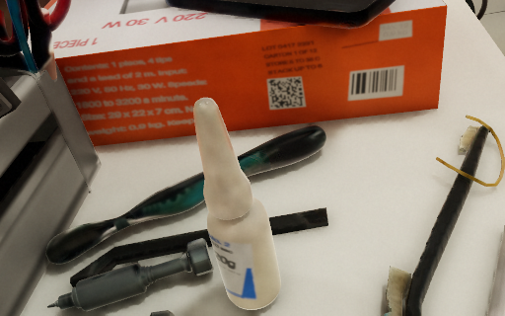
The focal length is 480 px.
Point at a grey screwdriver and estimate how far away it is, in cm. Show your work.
Position in the image: (94, 286)
Edges: (47, 307), (209, 253)
Span in pixels = sqrt((209 - 47)^2 + (307 - 253)^2) = 171 px
Real span ≈ 8.5 cm
Depth = focal length * real span / span in pixels = 480 * 8.5 / 171 = 23.9 cm
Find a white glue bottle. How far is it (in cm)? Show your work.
Position in the image: (239, 267)
Edges: (218, 264), (275, 247)
Span in pixels = sqrt((275 - 218)^2 + (264 - 247)^2) = 59 px
Real span ≈ 2.7 cm
Depth = focal length * real span / span in pixels = 480 * 2.7 / 59 = 22.0 cm
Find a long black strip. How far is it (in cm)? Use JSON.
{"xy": [456, 201], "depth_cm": 25.1}
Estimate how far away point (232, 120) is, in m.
0.343
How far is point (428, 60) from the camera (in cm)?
30.9
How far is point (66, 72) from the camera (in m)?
0.323
